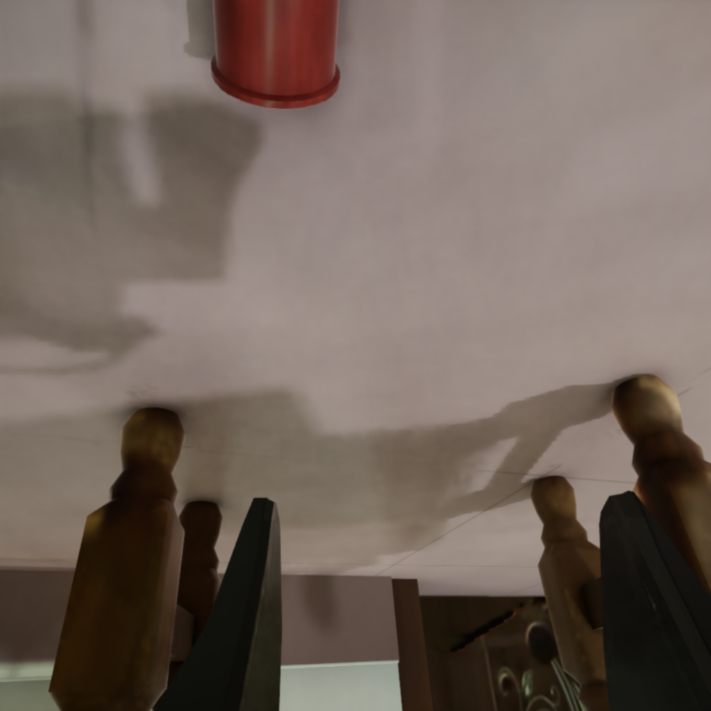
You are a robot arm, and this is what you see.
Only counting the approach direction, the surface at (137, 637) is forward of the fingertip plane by seven centimetres.
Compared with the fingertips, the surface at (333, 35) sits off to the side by three centimetres to the left.
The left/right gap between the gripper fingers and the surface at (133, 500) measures eighteen centimetres to the left.
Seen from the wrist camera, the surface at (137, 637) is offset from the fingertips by sixteen centimetres to the left.
